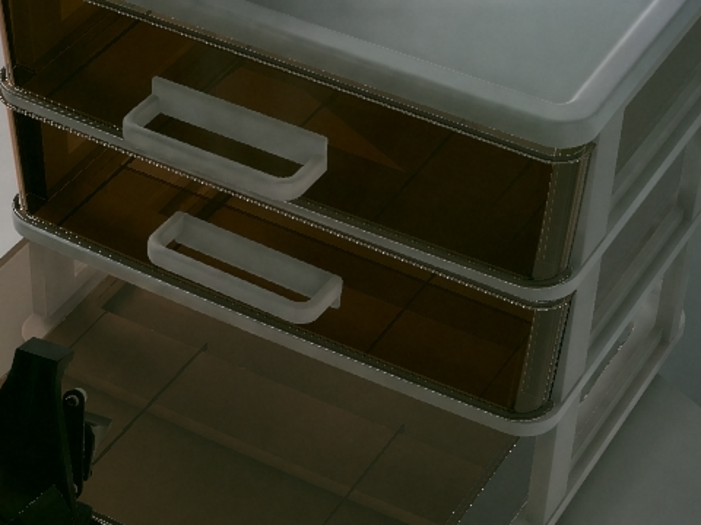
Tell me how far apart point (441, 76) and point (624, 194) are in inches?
5.58

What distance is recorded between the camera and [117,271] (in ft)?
3.75

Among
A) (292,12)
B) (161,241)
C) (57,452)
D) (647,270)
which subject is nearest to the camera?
(57,452)

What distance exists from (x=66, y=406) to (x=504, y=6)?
0.30m

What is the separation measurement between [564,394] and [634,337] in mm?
192

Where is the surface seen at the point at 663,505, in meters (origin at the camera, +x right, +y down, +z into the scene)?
(0.173, 0.134, 1.156)

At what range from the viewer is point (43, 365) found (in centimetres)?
88.6

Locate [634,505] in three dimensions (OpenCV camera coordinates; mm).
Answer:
(157, 134, 1155)

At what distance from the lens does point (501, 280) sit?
39.53 inches

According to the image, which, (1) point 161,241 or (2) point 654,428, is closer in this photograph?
(1) point 161,241

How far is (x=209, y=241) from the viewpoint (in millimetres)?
1088

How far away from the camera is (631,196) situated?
3.456 feet

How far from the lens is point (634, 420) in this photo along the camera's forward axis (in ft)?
3.96

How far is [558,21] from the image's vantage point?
1.01 meters

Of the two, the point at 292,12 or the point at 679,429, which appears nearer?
the point at 292,12

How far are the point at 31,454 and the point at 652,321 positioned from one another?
485mm

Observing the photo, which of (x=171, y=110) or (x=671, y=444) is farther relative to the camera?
(x=671, y=444)

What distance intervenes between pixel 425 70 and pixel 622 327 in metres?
0.23

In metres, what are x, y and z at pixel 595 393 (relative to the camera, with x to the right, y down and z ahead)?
(0.142, 0.076, 1.210)

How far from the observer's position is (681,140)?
3.589 feet

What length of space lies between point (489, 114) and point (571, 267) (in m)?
0.10

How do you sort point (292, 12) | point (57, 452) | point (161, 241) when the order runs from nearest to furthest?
point (57, 452)
point (292, 12)
point (161, 241)

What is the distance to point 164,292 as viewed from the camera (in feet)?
3.71
